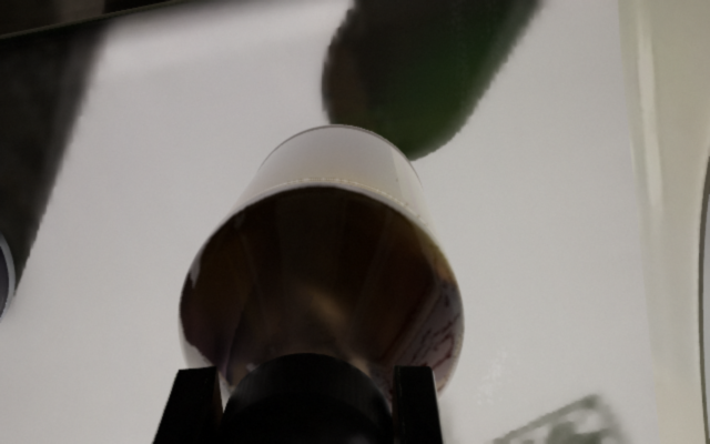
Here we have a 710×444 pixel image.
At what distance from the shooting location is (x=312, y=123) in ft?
1.088

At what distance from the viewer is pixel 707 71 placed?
0.288 metres

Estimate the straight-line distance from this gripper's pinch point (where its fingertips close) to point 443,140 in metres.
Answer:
0.219

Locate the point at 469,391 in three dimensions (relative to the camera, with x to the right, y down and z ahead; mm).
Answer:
(59, 87, 364)

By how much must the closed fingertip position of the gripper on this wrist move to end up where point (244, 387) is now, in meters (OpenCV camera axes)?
(-0.010, -0.005, -0.013)

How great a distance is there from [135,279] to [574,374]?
225 millimetres

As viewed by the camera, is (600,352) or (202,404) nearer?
(202,404)

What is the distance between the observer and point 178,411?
11.7cm

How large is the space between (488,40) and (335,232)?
0.201 meters

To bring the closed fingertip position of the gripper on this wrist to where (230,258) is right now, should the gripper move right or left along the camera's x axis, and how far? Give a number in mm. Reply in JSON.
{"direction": "left", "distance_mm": 19}

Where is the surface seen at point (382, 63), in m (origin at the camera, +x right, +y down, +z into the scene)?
(0.012, -0.072, 0.325)

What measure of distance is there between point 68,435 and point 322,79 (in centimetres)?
22.4

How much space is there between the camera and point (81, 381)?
36.0 centimetres

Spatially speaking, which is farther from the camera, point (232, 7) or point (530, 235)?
point (530, 235)

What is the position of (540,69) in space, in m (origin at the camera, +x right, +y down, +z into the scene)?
(0.086, -0.070, 0.327)

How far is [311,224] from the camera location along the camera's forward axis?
154 millimetres

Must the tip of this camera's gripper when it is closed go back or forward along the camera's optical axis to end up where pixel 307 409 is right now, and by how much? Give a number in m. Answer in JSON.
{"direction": "back", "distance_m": 0.023}

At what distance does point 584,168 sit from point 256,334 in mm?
241

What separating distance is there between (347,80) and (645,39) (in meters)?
0.132

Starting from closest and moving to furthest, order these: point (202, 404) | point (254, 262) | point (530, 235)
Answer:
point (202, 404), point (254, 262), point (530, 235)

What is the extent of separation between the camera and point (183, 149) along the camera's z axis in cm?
33.4

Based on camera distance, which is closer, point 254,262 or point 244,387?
point 244,387

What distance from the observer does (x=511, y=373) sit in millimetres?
362

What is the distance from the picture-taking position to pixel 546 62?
32.6 centimetres

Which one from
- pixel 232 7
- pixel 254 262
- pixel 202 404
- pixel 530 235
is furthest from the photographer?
pixel 530 235

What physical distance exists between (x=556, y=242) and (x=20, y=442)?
291 millimetres

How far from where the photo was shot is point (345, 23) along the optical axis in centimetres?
32.0
